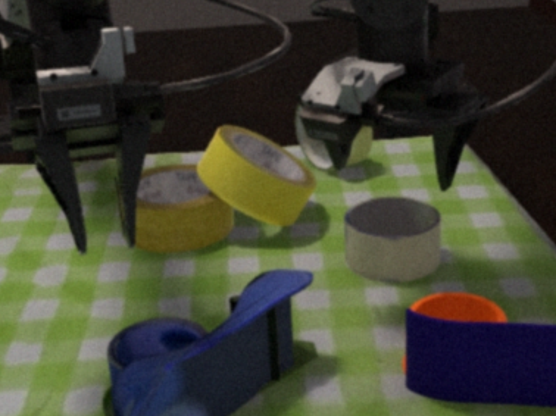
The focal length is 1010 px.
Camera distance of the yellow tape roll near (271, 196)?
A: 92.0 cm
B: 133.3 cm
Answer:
A: 92.0 cm
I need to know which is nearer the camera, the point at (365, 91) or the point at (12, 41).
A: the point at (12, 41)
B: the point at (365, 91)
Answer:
B: the point at (365, 91)
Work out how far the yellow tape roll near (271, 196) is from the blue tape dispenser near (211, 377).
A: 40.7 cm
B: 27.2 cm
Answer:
B: 27.2 cm
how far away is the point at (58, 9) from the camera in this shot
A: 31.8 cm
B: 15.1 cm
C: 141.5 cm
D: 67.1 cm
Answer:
D: 67.1 cm
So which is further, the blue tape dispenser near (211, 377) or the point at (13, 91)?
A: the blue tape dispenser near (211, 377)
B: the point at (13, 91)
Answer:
B: the point at (13, 91)
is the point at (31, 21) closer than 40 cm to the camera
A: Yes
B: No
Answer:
B: No
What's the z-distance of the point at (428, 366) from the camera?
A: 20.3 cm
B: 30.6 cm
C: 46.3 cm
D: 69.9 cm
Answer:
D: 69.9 cm
